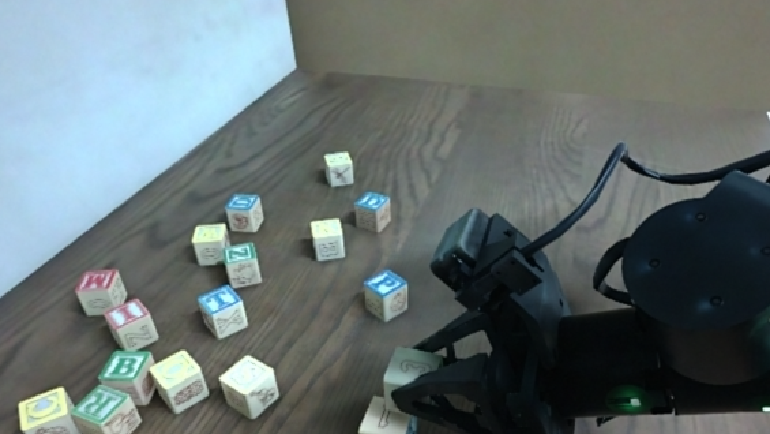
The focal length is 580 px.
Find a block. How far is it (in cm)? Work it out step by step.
Pixel: (180, 371)
Opposite edges: (167, 357), (192, 403)
Apparent size = sqrt((192 - 167)**2 + (403 - 357)**2) = 52 px
Real size ~ 4.1 cm
Distance = focal length * real size / apparent size = 580 * 4.1 / 52 = 45.7 cm
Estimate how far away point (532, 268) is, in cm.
25.0
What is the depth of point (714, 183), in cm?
74.0
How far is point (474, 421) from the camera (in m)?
0.339
